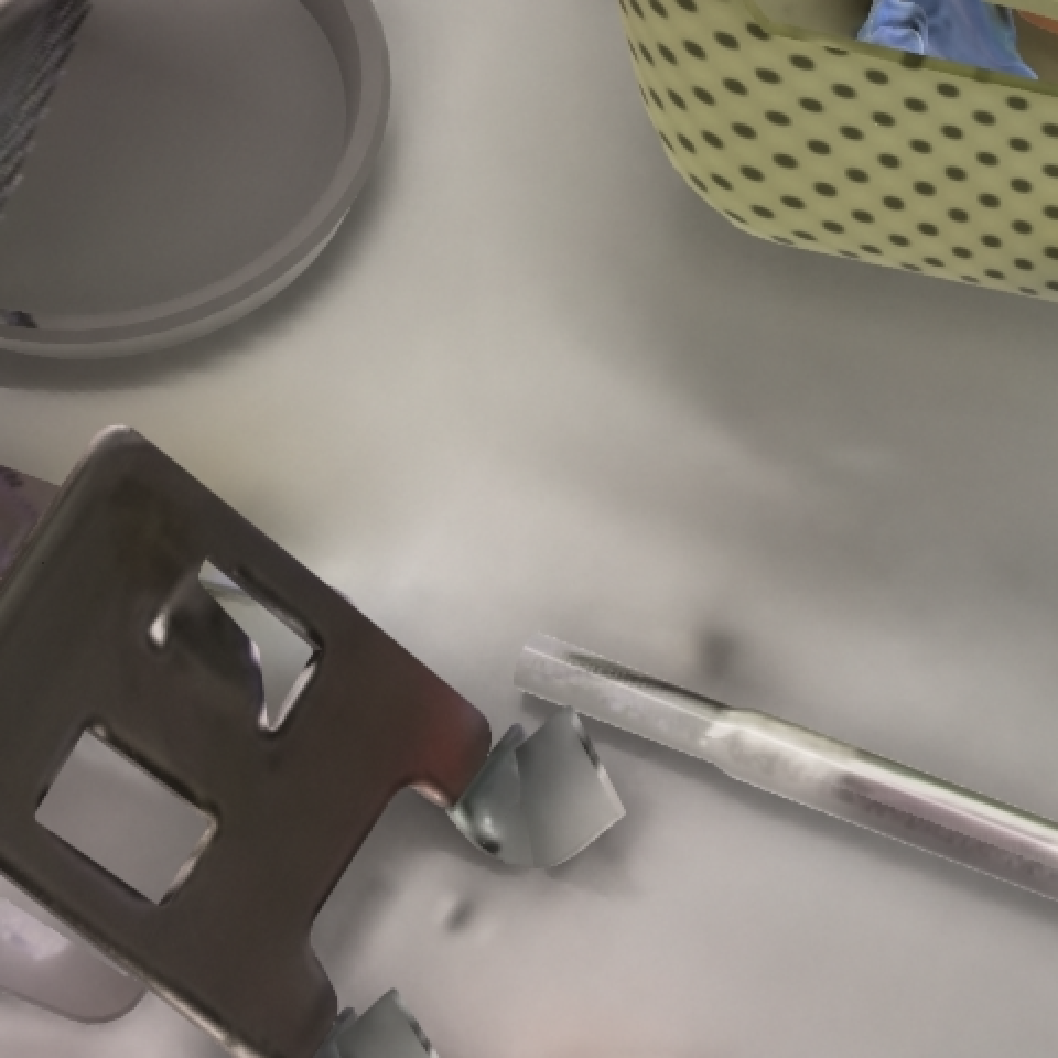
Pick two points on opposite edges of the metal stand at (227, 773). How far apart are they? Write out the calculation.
Actual size ≈ 6.5 cm
Endpoints: (71, 1020), (342, 593)
Size in pixels = √((342 - 71)² + (1020 - 593)²) = 506 px
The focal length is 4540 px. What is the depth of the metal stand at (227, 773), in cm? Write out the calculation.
Depth = focal length · actual size / size in pixels = 4540 · 6.5 / 506 = 58.3 cm
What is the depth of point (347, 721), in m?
0.575
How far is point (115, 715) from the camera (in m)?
0.549
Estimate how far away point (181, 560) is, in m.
0.558
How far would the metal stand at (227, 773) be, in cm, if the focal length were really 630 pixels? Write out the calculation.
Depth = focal length · actual size / size in pixels = 630 · 6.5 / 506 = 8.1 cm
